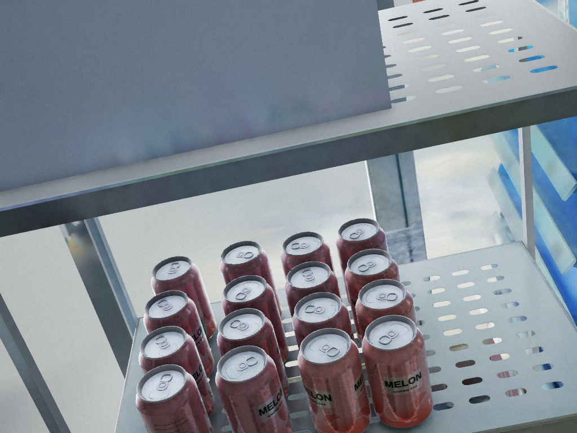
### The white rack at column 53, row 203 — depth? (in cm) Tell me briefly.
About 58.4 cm.

### Please report the distance between the lens and the pink can at column 340, row 374. (in cm) Answer in a sentence.
The depth is 72.0 cm.

### How far is the surface at column 568, row 286 from me, looking through this camera? (in cm) Tell me briefly.
About 115.9 cm.

### I need the actual distance from the surface at column 493, row 424 to the white rack at column 53, row 203, not the on-screen one. (in cm) Tell me briefly.
roughly 49.3 cm

### Would you say the surface at column 493, row 424 or the surface at column 327, row 251 is farther from the camera? Answer in a sentence.
The surface at column 327, row 251 is further away.

